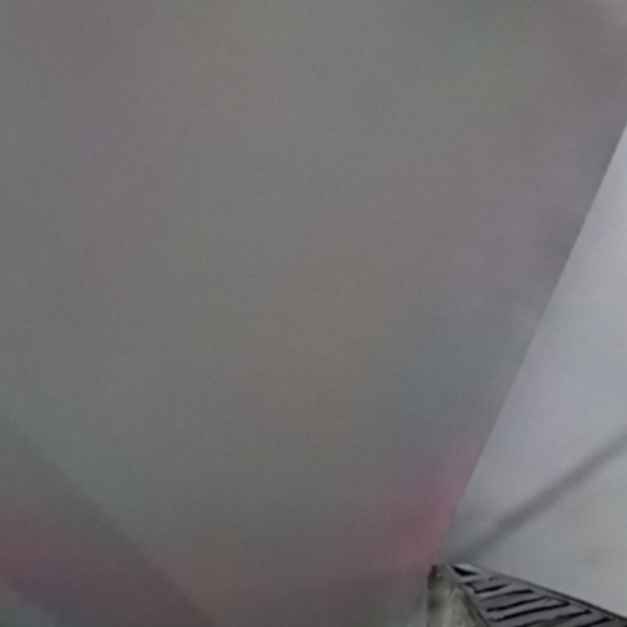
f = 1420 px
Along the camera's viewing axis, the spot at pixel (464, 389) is 18.4 cm out.
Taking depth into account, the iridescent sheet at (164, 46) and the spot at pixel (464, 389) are 5.8 cm apart.
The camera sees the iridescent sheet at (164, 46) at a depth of 16.7 cm.
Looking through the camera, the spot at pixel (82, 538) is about 18.6 cm away.
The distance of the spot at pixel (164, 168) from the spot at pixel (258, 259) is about 1.6 cm.
